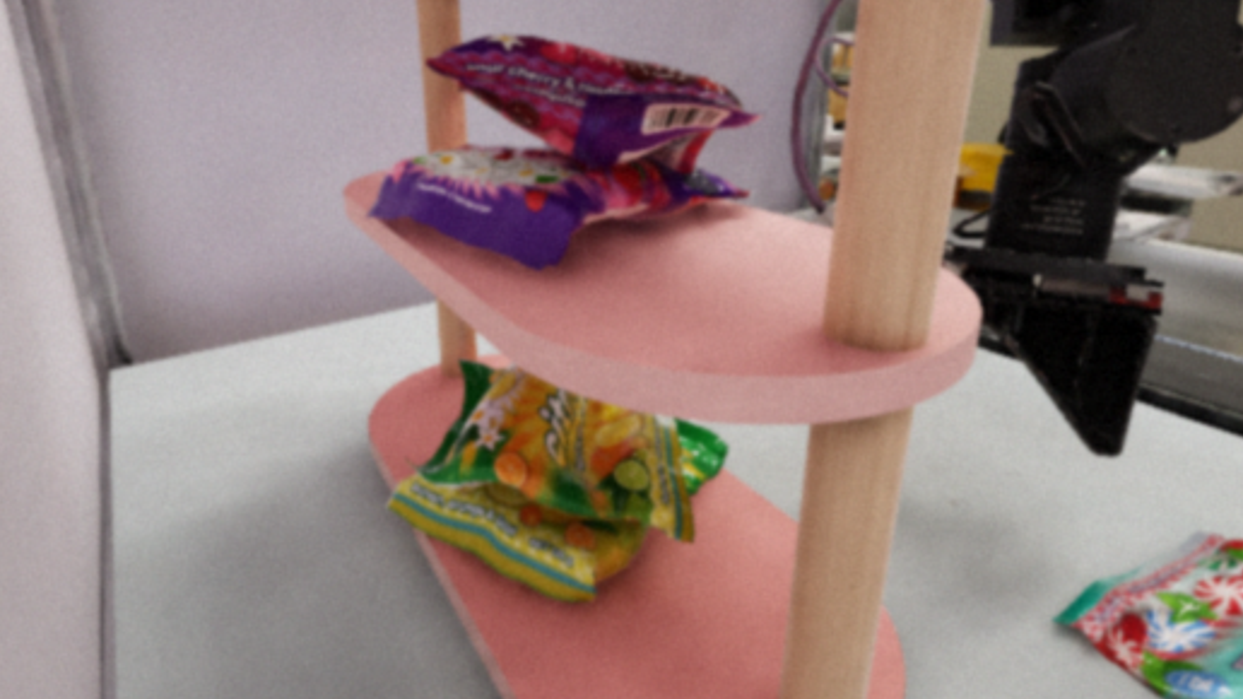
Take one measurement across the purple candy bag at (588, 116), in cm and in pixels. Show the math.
Real size ≈ 4.4 cm
Endpoints: (579, 160), (603, 53)
Size in the image = √((603 - 579)² + (160 - 53)²) = 110 px
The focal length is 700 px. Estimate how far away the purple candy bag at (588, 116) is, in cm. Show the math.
Depth = focal length × real size / size in the image = 700 × 4.4 / 110 = 28.0 cm
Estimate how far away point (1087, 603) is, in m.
0.354
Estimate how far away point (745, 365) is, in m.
0.193
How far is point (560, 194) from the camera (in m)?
0.272
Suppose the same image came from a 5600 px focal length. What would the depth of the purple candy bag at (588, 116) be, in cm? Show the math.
Depth = focal length × real size / size in the image = 5600 × 4.4 / 110 = 224.0 cm
